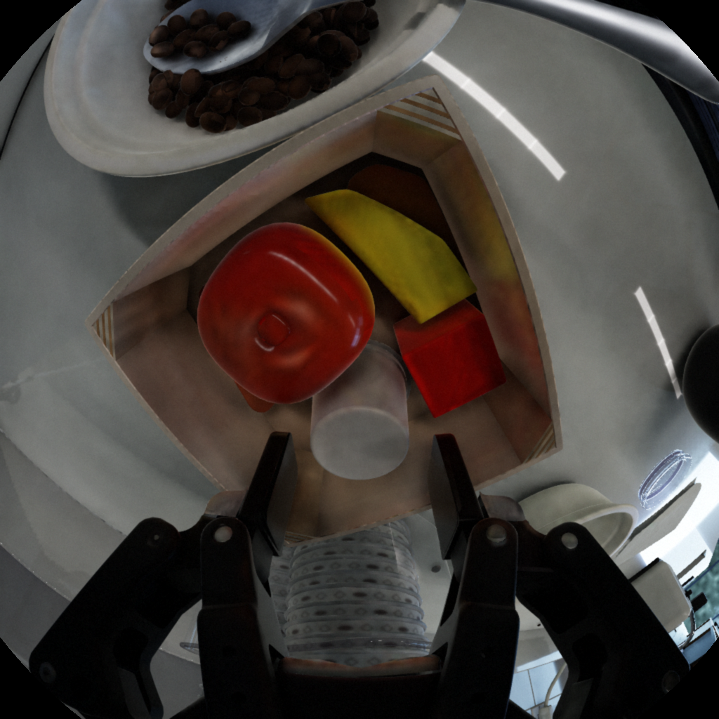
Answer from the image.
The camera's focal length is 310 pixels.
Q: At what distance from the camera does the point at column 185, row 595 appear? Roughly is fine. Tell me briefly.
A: 6 cm from the camera.
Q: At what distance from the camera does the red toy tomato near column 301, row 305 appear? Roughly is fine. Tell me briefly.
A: 8 cm from the camera.
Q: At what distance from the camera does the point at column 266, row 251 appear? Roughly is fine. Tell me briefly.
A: 7 cm from the camera.
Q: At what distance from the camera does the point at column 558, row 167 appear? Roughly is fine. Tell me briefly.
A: 11 cm from the camera.
